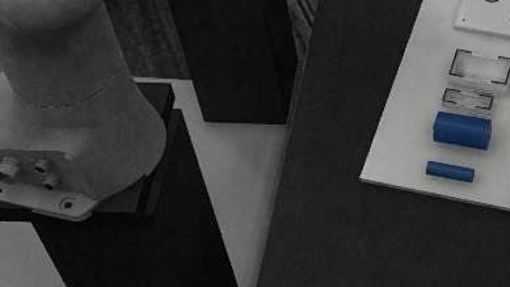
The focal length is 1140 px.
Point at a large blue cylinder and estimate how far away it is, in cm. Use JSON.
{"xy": [455, 133], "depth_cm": 121.0}
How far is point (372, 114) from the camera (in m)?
1.27
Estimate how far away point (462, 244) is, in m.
1.16
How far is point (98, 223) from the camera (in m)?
1.19
